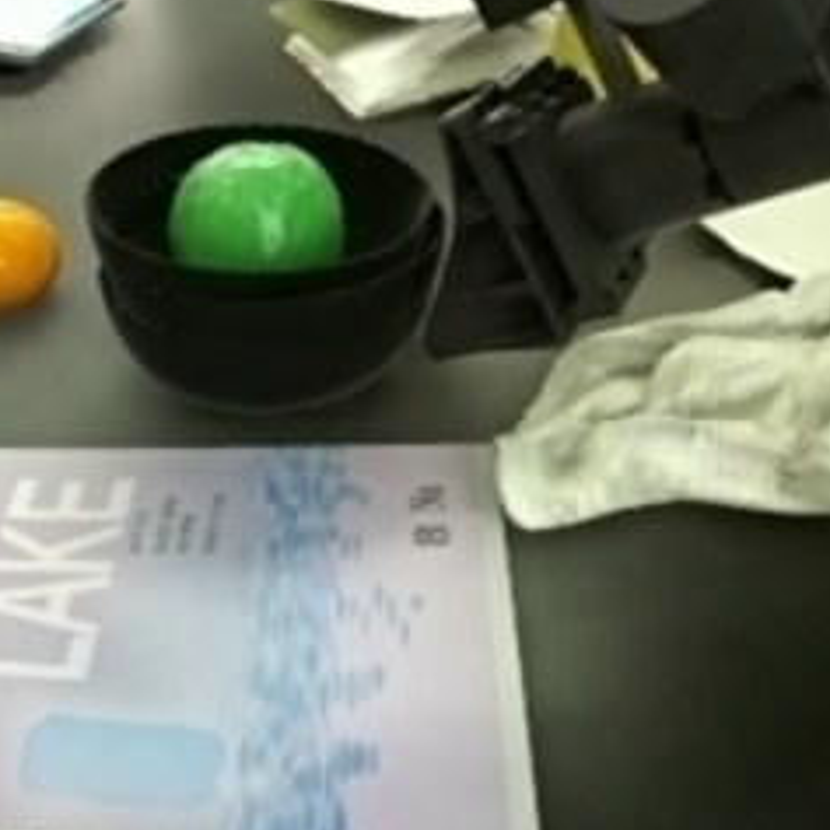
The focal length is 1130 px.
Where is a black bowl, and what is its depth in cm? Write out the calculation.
Pixel: (365, 190)
Endpoints: (87, 211), (429, 211)
Apparent size = 429 - 87 = 342 px
Physical size ~ 16.6 cm
Distance = focal length * physical size / apparent size = 1130 * 16.6 / 342 = 54.8 cm
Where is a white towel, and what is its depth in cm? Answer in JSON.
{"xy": [618, 407], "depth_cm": 49.7}
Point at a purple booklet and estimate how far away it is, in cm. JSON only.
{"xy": [47, 583], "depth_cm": 41.5}
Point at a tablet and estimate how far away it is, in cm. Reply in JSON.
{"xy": [29, 29], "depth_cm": 98.6}
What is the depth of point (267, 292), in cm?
45.5
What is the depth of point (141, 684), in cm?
37.4
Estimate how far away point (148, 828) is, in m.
0.319
